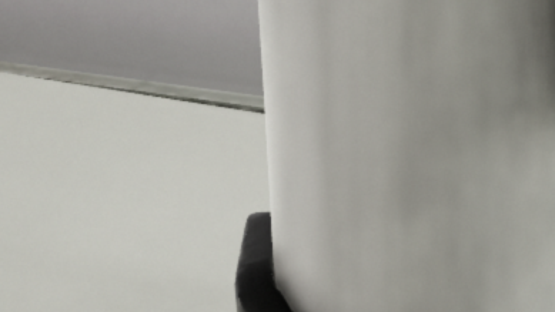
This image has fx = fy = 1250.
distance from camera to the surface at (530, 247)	3.6 inches
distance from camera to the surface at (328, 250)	3.9 inches
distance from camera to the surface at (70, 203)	23.0 inches
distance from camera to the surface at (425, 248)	3.7 inches
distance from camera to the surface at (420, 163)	3.5 inches
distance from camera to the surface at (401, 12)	3.2 inches
